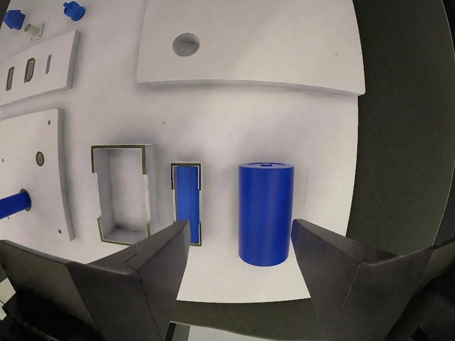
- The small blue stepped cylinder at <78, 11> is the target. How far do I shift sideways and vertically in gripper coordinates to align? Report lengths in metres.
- Left: 0.130 m, then up: 0.154 m
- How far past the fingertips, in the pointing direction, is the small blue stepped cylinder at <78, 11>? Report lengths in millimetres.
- 49 mm
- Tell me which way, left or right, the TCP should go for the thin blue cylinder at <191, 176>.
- Left
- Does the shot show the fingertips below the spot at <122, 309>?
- Nope
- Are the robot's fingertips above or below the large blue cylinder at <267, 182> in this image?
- Below
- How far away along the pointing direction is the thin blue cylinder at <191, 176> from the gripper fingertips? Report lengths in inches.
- 1.2 in
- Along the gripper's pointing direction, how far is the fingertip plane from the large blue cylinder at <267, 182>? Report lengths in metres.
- 0.012 m
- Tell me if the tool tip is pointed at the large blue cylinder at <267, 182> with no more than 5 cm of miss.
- Yep
